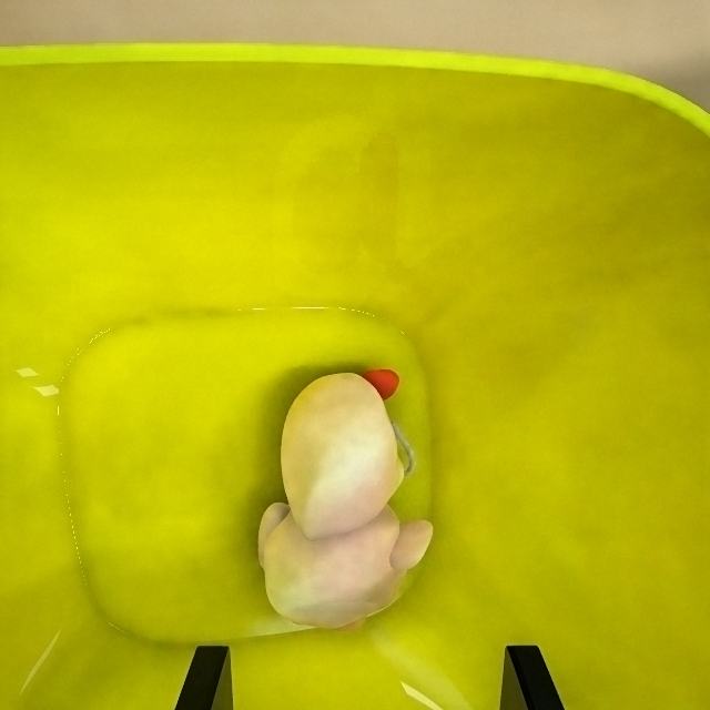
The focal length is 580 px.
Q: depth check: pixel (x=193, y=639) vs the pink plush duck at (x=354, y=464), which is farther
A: pixel (x=193, y=639)
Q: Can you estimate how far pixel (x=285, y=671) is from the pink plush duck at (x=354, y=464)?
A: 8.7 centimeters
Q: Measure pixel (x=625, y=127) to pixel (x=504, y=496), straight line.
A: 10.5 centimeters
